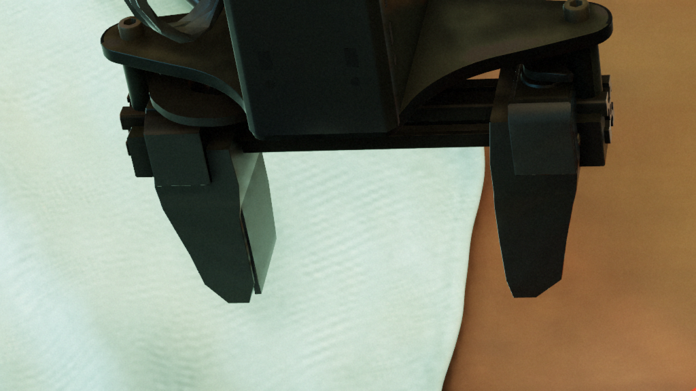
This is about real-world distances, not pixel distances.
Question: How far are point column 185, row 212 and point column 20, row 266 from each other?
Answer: around 69 mm

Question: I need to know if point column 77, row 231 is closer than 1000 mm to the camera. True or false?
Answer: true

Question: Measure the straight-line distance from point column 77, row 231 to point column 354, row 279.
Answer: around 65 mm

